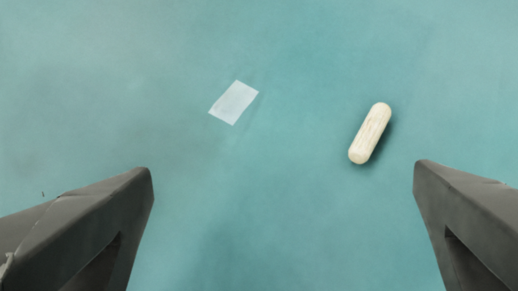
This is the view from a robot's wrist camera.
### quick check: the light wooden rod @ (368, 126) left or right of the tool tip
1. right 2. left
1. right

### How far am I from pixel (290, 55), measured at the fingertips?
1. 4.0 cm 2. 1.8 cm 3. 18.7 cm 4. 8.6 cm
4. 8.6 cm

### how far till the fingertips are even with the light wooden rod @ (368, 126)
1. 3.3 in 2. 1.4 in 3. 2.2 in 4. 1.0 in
3. 2.2 in

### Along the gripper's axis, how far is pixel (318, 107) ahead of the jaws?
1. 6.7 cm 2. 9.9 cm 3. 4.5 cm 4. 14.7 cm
1. 6.7 cm

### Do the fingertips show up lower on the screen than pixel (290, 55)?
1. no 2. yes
2. yes

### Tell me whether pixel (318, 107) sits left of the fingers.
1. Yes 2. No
2. No

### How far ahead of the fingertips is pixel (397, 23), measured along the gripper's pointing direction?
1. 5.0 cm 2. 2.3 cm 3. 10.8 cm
3. 10.8 cm

